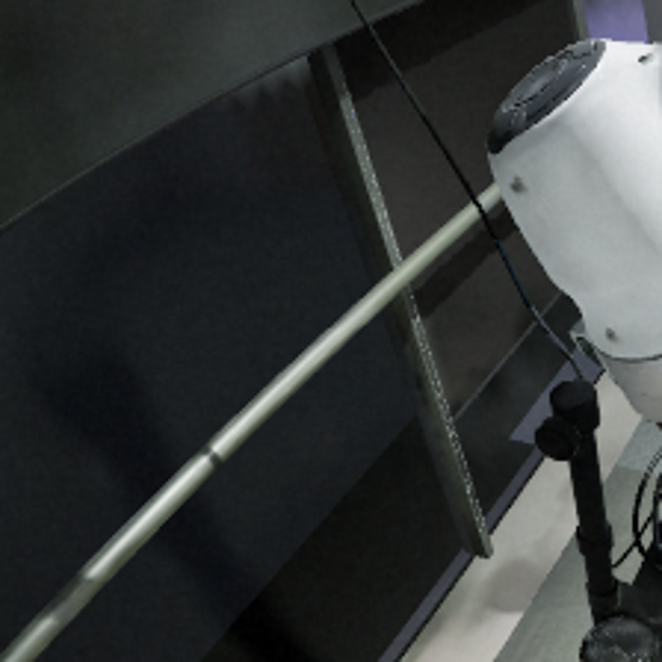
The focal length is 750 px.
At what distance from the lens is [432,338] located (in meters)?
1.578

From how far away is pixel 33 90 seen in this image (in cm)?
77.7

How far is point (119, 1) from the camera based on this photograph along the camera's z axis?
83.1 centimetres

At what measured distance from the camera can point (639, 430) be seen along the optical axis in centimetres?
204.6

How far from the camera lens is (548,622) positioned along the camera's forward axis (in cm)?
162.7

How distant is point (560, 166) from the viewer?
292 millimetres

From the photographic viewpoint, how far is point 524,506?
77.11 inches

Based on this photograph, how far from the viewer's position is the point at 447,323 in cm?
161.0
